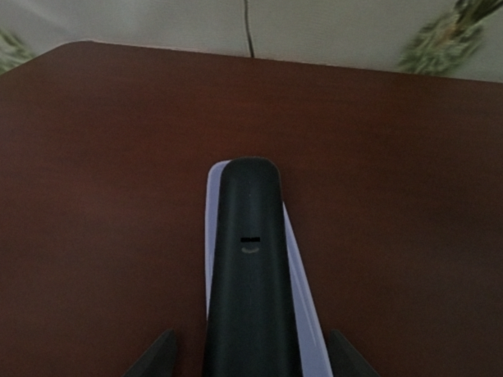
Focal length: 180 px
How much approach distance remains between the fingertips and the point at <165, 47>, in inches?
10.7 in

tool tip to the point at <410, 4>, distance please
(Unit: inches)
12.0 in

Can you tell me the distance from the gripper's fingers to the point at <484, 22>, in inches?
13.7 in

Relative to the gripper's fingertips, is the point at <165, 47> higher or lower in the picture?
higher

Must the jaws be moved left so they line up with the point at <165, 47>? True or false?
true

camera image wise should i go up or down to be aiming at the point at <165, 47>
up

